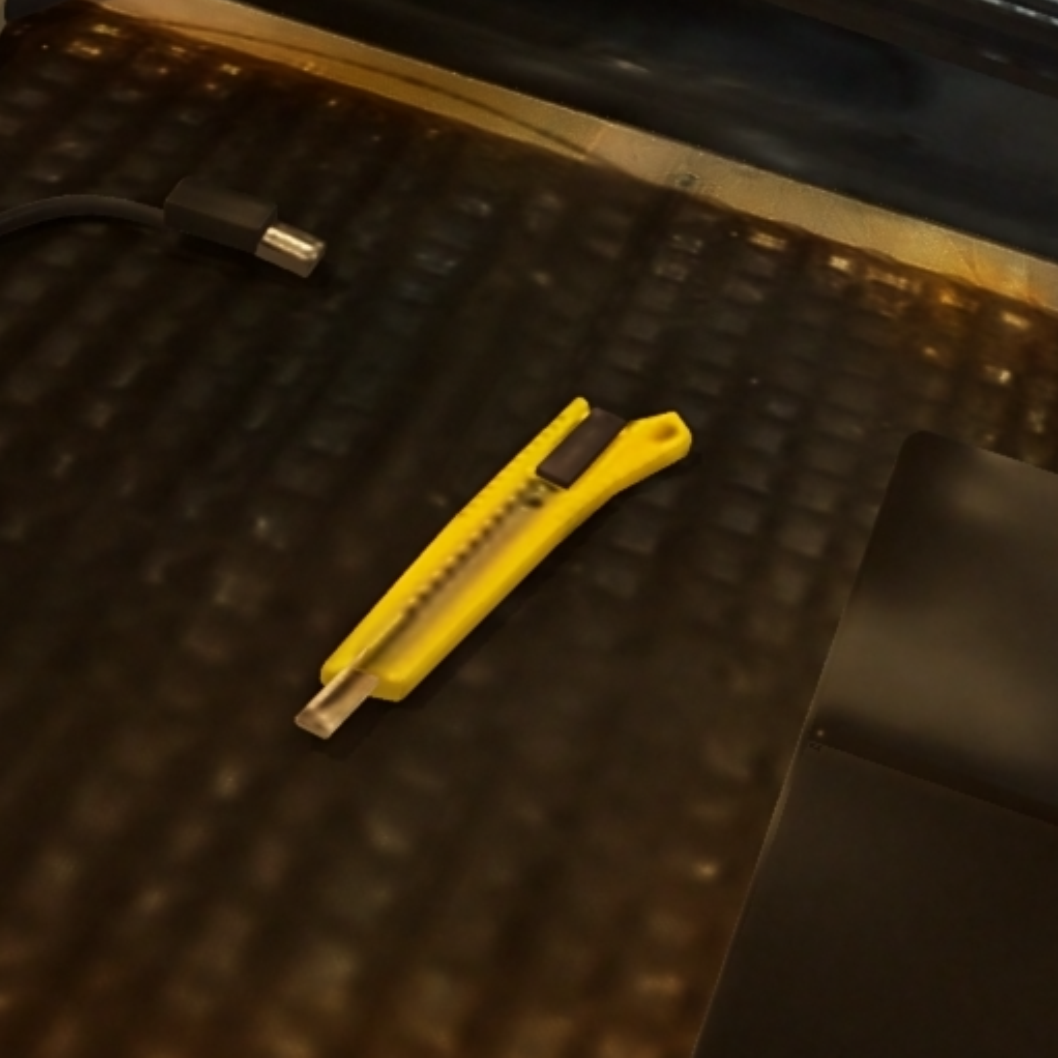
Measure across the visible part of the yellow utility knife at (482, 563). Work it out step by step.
True span: about 2.0 cm
Edges: (447, 523), (508, 594)
Span in pixels = sqrt((508 - 447)^2 + (594 - 523)^2) = 94 px
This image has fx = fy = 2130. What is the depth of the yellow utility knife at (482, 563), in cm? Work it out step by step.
Depth = focal length * true span / span in pixels = 2130 * 2.0 / 94 = 45.3 cm
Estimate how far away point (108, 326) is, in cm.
47.0
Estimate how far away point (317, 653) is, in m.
0.411
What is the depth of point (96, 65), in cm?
54.8
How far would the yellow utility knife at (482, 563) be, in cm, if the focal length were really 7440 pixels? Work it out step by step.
Depth = focal length * true span / span in pixels = 7440 * 2.0 / 94 = 158.3 cm
